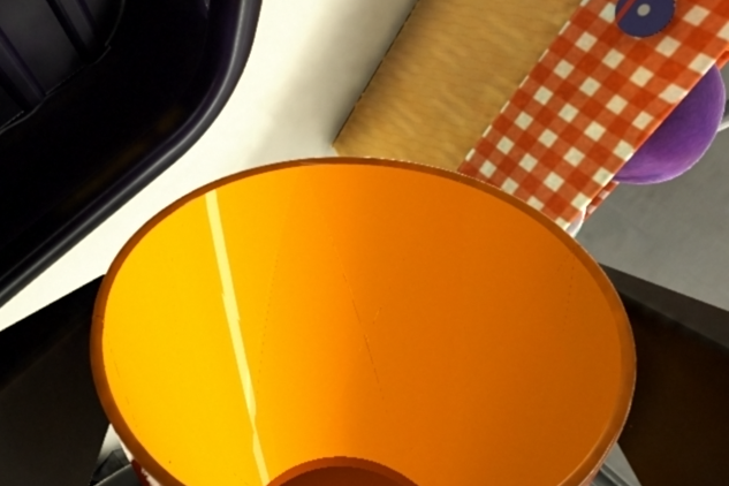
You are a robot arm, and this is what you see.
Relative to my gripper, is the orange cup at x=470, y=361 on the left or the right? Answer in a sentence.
I'm going with right.
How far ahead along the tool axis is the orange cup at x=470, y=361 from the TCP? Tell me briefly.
Roughly 11mm ahead of the tips.
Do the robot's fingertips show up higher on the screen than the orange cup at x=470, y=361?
Yes.
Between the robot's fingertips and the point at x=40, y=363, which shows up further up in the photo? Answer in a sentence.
In the photo, the robot's fingertips appear further up.
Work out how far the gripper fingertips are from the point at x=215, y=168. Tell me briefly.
Approximately 122mm.
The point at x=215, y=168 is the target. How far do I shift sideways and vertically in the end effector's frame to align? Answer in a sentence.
It's 34mm left and 17mm down.
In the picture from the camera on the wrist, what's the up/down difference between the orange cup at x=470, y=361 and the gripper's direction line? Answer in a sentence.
I'd say 22mm down.
